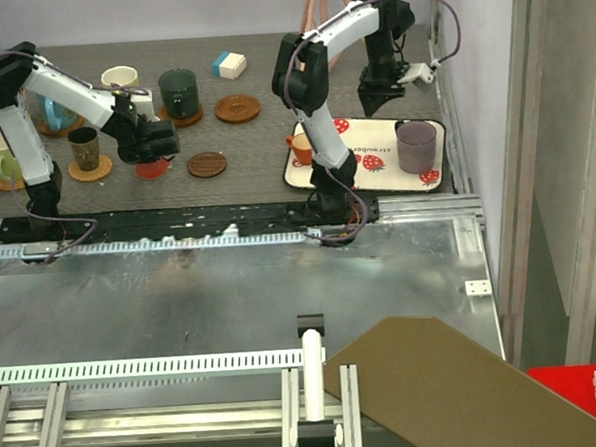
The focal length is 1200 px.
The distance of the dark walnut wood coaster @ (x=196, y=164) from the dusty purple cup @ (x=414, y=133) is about 49 cm.
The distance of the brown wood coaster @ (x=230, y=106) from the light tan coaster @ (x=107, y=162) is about 34 cm.
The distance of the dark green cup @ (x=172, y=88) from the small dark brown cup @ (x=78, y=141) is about 29 cm.
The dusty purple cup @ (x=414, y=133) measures 9 cm across.
